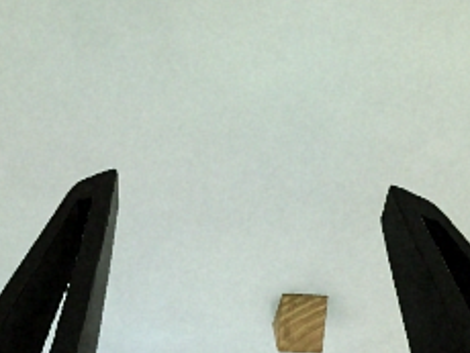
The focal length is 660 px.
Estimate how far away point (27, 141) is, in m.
0.242
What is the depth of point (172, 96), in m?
0.218
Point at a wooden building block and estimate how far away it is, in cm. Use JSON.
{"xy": [305, 333], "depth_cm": 35.4}
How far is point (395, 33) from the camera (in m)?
0.191
